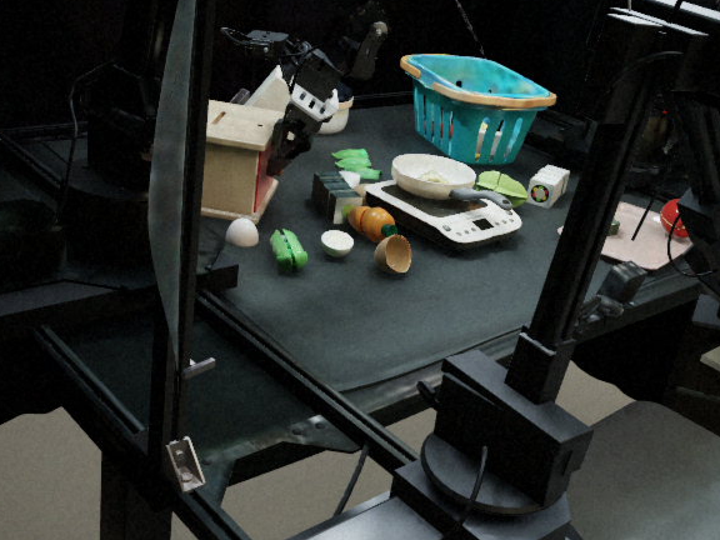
Q1. Depth-wise, which is further back, the white pan at (409, 168) or the white egg at (235, 234)?
A1. the white pan

Q2. The white block at (536, 193) is how far from the camera? Roughly is fine.
A2. 1.4 m

Q3. what is distance of the teal basket at (515, 111) to the camera
Roughly is fine.
A3. 1.5 m

